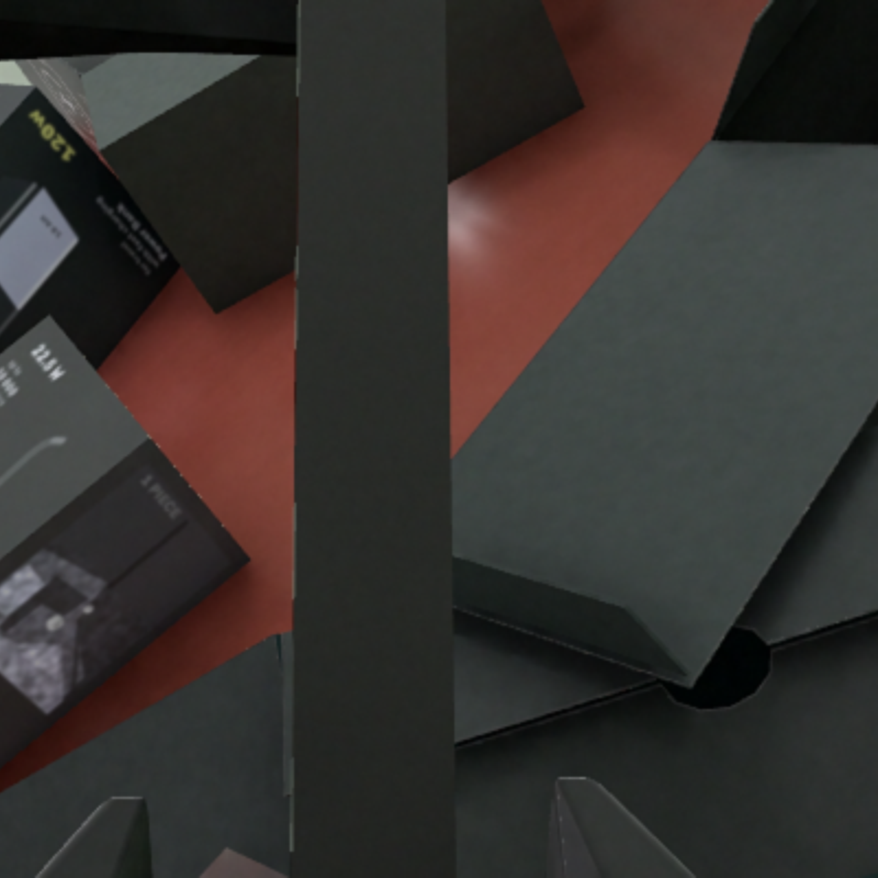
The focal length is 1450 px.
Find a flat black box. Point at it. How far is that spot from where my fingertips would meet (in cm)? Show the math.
Where the fingertips would meet: pixel (346, 854), depth ≈ 11.2 cm
Flat black box: pixel (400, 494), depth ≈ 11.2 cm
Ahead = object depth - fingertip depth = 11.2 - 11.2 = 0.0 cm
Right of the fingertips ≈ 0.4 cm
Down from the fingertips ≈ -2.8 cm
Straight-line distance = √(ahead² + right² + down²) = √(0.0² + 0.4² + (-2.8)²) = 2.8 cm
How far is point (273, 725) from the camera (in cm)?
35.6
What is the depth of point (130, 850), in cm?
10.1
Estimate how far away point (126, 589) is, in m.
0.491
